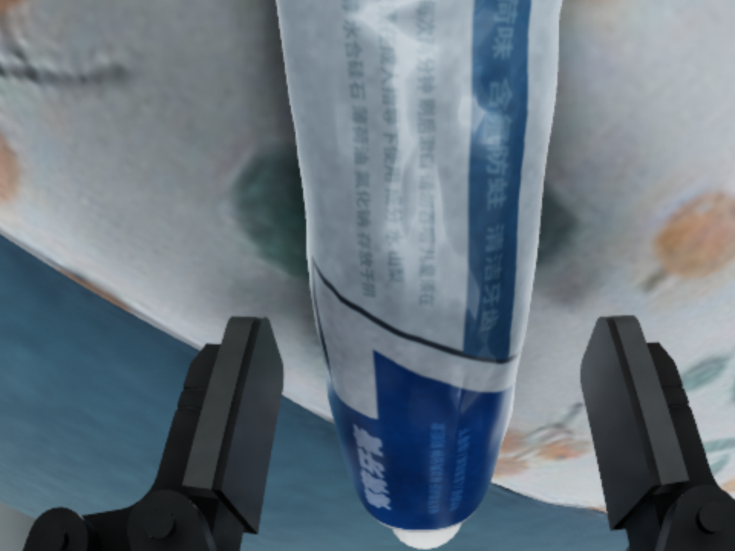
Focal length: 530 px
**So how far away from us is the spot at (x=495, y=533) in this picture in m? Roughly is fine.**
I'd say 0.24 m.

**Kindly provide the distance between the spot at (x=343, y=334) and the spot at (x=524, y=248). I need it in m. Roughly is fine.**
Estimated: 0.03 m.

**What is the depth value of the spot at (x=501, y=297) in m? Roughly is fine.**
Close to 0.08 m.

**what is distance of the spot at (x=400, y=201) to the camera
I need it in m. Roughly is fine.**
The camera is 0.07 m from the spot at (x=400, y=201).

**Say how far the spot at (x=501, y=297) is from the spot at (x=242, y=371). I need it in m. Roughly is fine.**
Just about 0.05 m.

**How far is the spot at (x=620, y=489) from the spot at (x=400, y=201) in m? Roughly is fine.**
Best guess: 0.06 m.

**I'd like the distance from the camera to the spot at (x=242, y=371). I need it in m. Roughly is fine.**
Looks like 0.09 m.

